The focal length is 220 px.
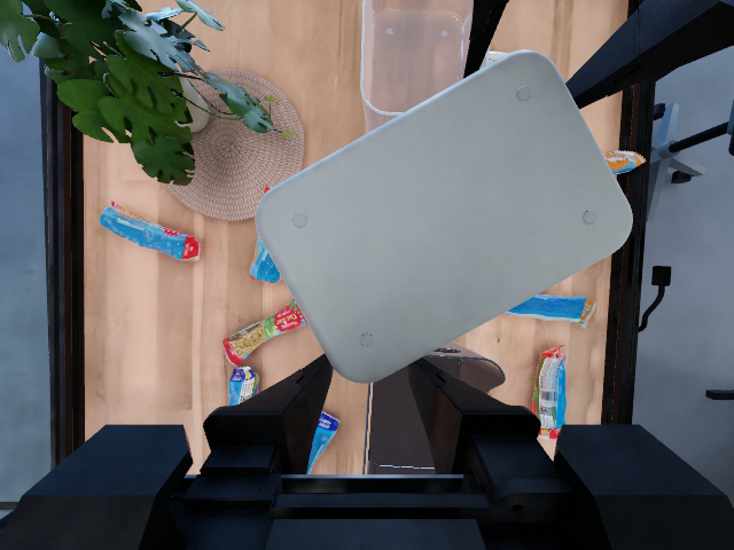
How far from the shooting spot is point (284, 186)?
0.113 m

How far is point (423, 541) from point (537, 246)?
0.407ft

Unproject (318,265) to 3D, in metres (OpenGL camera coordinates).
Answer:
(-0.026, 0.005, -0.114)

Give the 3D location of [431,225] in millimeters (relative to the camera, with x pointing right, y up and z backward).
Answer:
(34, 26, -113)

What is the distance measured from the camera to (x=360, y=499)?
0.064 metres

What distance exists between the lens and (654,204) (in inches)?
42.43

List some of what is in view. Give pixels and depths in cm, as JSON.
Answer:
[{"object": "blue granola bar", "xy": [171, 244], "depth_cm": 27.2}, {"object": "green potted plant", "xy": [168, 105], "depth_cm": 19.2}, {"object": "light gray plastic bin", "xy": [485, 175], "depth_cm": 11.2}]

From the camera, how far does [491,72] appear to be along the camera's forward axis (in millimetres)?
111

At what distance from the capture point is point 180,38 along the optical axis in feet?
0.635

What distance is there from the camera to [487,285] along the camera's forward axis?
11.3 centimetres

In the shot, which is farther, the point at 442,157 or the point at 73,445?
the point at 73,445

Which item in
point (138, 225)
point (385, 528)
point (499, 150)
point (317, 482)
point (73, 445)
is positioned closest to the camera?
point (385, 528)

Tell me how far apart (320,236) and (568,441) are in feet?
0.397

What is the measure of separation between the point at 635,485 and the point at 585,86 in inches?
6.64

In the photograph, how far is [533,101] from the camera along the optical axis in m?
0.111

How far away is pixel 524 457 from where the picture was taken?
7.1 centimetres

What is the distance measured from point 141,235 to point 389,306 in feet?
1.112

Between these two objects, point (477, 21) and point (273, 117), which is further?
point (273, 117)
